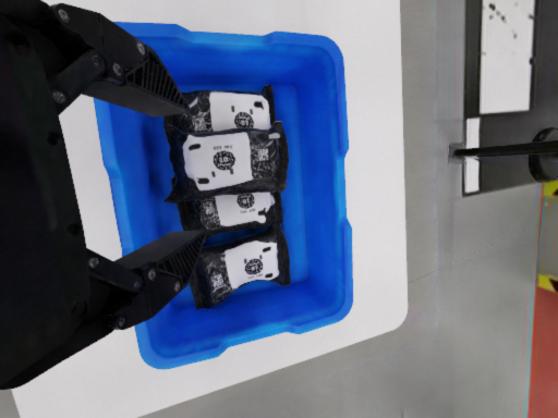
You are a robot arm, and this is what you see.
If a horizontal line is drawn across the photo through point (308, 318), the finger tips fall above it.
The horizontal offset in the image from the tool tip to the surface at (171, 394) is 110 millimetres to the left.
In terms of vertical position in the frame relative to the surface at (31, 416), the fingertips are further up.
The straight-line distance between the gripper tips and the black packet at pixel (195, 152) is 76 millimetres.
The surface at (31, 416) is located 404 millimetres from the end effector's fingertips.
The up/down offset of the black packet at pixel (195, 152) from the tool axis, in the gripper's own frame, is 18 millimetres up.
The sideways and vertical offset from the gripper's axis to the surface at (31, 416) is 257 millimetres to the left and 306 millimetres down.
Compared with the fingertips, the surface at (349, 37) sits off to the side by 135 millimetres to the right.
